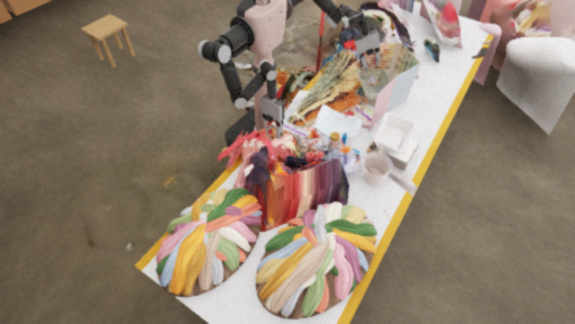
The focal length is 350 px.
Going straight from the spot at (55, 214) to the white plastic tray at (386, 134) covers 239 cm.
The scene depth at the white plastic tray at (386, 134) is 217 cm.
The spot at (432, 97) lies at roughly 250 cm from the camera.
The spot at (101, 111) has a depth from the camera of 316 cm.
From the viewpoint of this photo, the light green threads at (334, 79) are 253 cm away.
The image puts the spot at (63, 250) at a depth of 236 cm.
